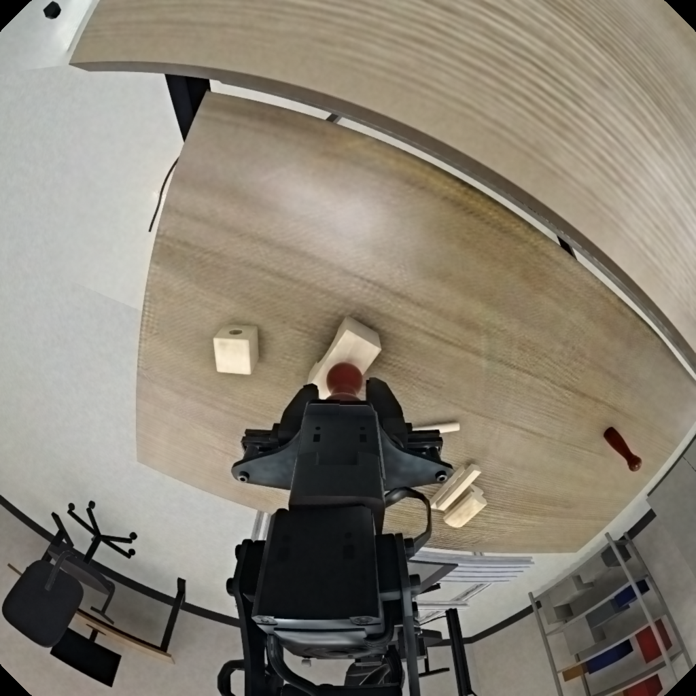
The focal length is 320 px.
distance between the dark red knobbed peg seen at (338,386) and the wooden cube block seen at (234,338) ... 8.8cm
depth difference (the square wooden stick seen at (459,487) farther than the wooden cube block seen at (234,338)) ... 8.0cm
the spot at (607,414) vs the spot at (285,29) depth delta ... 23.2cm
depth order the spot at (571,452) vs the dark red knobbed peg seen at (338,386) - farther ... the spot at (571,452)
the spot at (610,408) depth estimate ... 29.5cm
